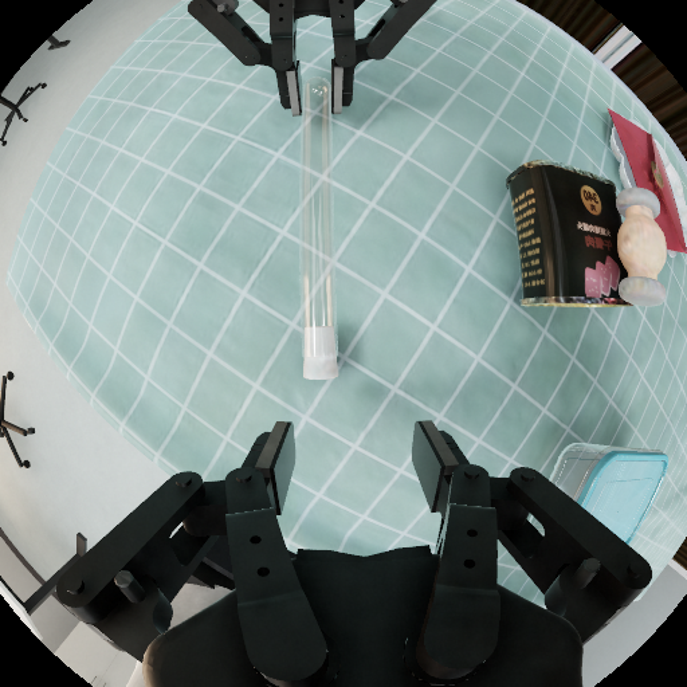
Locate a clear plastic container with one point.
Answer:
(569,475)

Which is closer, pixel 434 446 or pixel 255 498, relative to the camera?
pixel 255 498

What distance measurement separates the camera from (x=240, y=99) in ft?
0.56

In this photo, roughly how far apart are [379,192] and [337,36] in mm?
109

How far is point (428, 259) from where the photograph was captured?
184mm

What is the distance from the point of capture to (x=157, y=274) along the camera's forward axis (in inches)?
7.20

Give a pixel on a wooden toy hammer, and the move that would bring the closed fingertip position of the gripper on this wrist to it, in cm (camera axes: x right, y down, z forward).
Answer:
[638,231], offset (17.1, -11.1, -2.0)

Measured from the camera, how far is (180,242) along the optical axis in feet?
0.59

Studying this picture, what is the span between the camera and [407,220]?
0.594ft

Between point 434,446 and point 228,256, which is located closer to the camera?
point 434,446

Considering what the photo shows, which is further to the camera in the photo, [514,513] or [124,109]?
[124,109]

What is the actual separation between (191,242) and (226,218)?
0.101 ft

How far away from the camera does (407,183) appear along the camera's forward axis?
0.18 m

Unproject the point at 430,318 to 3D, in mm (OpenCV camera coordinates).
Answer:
(57, -16, 186)

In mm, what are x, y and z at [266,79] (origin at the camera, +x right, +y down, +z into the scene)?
(-65, -222, 169)

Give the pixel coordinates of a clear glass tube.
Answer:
[314,235]

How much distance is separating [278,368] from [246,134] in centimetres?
17.8

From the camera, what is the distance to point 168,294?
184mm

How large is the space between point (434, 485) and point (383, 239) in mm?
149

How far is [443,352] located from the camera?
18.8cm
